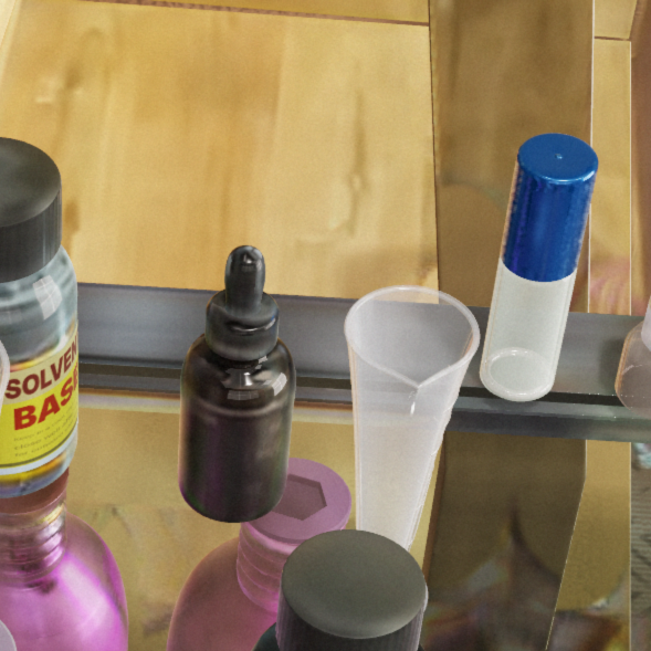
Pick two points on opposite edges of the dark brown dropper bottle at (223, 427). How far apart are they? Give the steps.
True size ~ 3.5 cm
Edges: (179, 425), (290, 432)
Size in the image = sqrt((290 - 179)**2 + (432 - 425)**2) = 111 px
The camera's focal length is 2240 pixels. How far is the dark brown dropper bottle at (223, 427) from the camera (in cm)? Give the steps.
Depth = focal length * true size / size in the image = 2240 * 3.5 / 111 = 70.6 cm
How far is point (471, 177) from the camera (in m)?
0.823
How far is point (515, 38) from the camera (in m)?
0.777
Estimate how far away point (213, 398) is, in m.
0.678
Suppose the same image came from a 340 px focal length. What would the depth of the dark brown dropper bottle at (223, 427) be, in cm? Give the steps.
Depth = focal length * true size / size in the image = 340 * 3.5 / 111 = 10.7 cm
